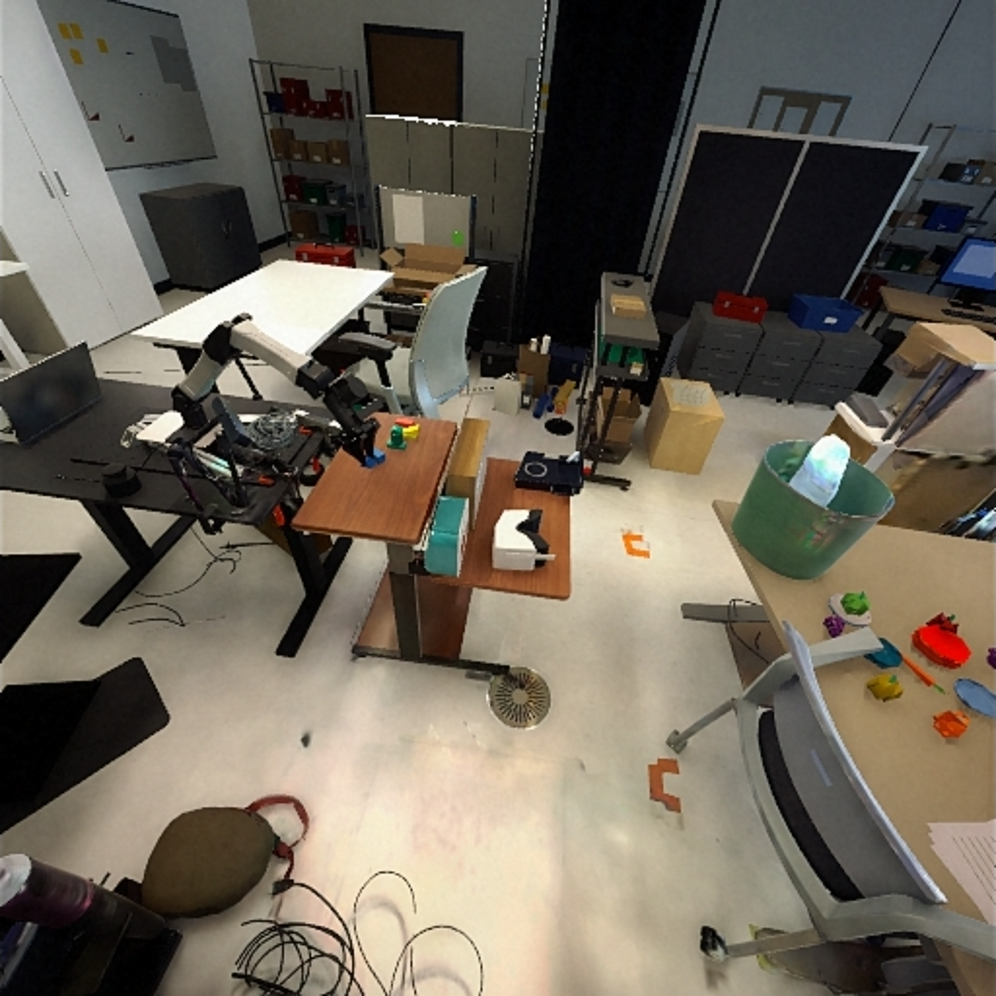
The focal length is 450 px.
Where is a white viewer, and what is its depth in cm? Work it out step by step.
Position in the image: (518, 532)
Opposite edges: (523, 509), (523, 569)
Span in pixels = 569 - 509 = 60 px
Actual span ≈ 18.1 cm
Depth = focal length × actual span / span in pixels = 450 × 18.1 / 60 = 135.8 cm
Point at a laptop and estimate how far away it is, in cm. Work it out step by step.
Position in the image: (37, 397)
Opposite edges: (30, 365), (59, 424)
Span in pixels = √((59 - 30)² + (424 - 365)²) = 66 px
Actual span ≈ 21.0 cm
Depth = focal length × actual span / span in pixels = 450 × 21.0 / 66 = 143.2 cm
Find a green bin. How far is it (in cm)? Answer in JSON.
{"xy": [804, 528], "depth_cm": 128.0}
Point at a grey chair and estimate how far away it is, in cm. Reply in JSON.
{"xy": [425, 382], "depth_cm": 202.3}
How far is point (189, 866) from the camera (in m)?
1.141
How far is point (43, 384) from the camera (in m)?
1.355
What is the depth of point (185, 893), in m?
1.107
